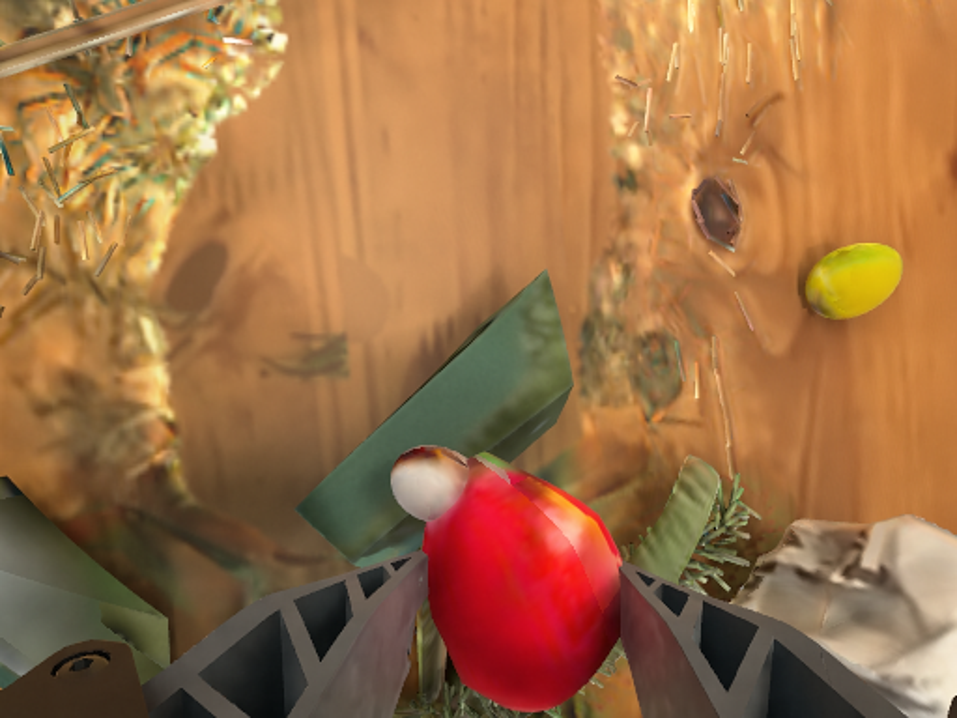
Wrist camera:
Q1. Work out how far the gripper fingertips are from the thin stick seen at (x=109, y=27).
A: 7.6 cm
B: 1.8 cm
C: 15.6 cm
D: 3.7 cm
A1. C

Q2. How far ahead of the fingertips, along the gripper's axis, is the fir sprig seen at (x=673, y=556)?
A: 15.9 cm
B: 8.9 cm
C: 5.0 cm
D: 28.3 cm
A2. C

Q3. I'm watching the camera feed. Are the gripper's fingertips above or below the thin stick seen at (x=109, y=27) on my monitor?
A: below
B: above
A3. A

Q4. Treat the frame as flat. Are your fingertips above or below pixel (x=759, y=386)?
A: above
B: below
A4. B

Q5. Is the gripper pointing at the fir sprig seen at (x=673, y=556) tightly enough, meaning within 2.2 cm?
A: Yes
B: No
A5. B

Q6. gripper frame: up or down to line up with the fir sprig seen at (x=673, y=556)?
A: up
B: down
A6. B

